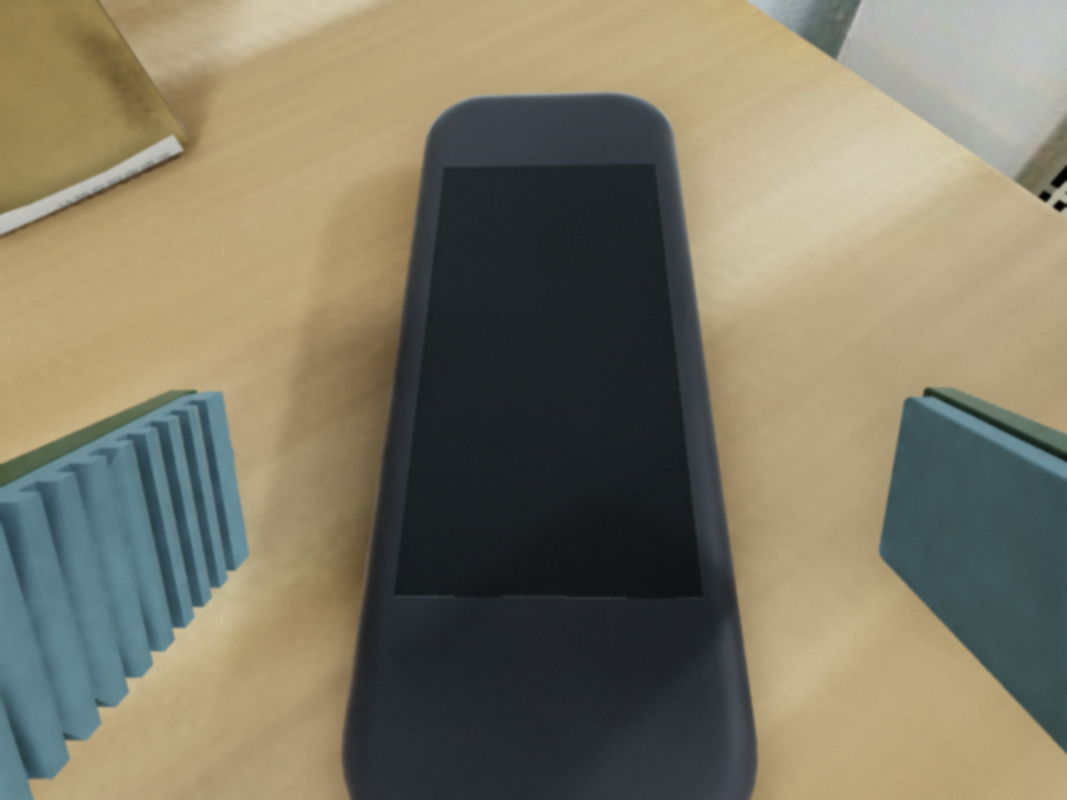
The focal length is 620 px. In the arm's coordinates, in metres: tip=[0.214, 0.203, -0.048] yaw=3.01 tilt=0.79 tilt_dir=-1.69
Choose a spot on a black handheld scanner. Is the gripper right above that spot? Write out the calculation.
Black handheld scanner: pixel (484, 553)
Spot straight below the gripper: (554, 526)
Gap right in the image ≈ -0.012 m
Gap up in the image ≈ -0.005 m
Image right, in the arm's axes = (cos(yaw), sin(yaw)) = (cos(3.01), sin(3.01)) = (-0.991, 0.131)
Image up, in the arm's axes = (-sin(yaw), cos(yaw)) = (-0.131, -0.991)
Move = gap right × image right + gap up × image up = -0.012 × (-0.991, 0.131) + (-0.005) × (-0.131, -0.991) = (0.013, 0.003) m
Goal = tip + move = (0.214, 0.203) + (0.013, 0.003) = (0.227, 0.206) m
Length of the move = √(0.013² + 0.003²) = 0.013 m
Lined up (within 0.02 m)? 0.013 < 0.02, so yes
